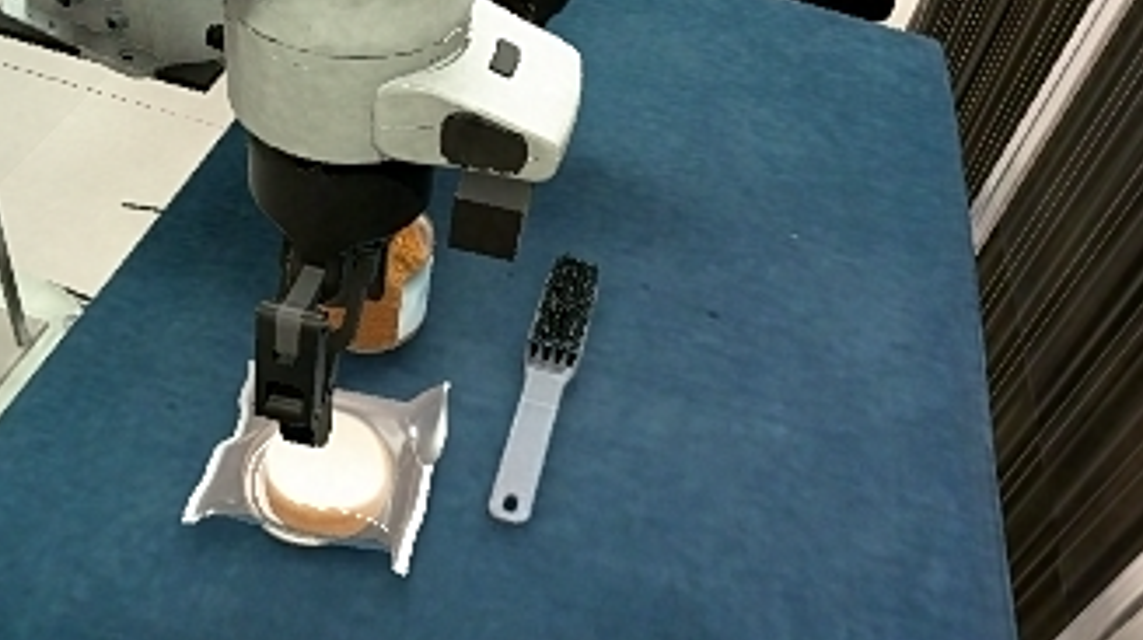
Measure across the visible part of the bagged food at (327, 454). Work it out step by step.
Physical size ≈ 11.7 cm
Edge pixels: (234, 431), (429, 479)
Size in the image = √((429 − 234)² + (479 − 431)²) = 201 px
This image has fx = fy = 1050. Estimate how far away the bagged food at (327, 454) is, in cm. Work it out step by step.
Depth = focal length × physical size ÷ size in the image = 1050 × 11.7 ÷ 201 = 61.1 cm
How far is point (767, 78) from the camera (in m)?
1.010
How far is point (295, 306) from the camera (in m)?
0.393
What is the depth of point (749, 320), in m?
0.765
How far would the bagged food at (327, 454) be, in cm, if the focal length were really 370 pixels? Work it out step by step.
Depth = focal length × physical size ÷ size in the image = 370 × 11.7 ÷ 201 = 21.5 cm
